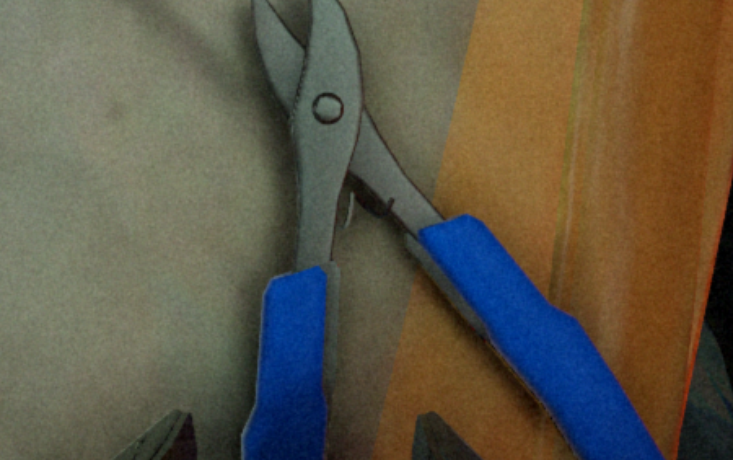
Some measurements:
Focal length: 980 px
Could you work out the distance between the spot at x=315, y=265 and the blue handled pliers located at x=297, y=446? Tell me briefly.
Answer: Roughly 0.028 m in a straight line.
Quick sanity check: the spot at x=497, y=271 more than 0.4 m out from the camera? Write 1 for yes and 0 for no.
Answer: 0
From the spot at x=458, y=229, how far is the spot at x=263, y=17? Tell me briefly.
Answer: It comes to 0.046 m.
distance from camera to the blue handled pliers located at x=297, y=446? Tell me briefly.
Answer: The camera is 0.155 m from the blue handled pliers located at x=297, y=446.
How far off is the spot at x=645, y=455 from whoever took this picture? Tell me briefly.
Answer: The depth is 0.165 m.
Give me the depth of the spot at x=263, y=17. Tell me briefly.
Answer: Estimated at 0.158 m.
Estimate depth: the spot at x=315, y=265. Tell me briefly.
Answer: Approximately 0.158 m.
